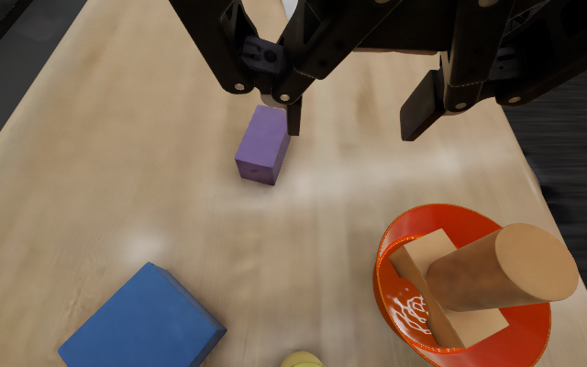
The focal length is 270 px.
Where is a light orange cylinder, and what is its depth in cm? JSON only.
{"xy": [513, 250], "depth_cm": 13.5}
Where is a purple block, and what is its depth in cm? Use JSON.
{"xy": [257, 153], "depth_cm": 25.6}
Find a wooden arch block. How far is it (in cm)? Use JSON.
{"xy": [455, 325], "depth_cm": 18.7}
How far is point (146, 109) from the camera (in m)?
0.329
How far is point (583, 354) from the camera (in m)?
0.216
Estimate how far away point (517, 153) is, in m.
0.307
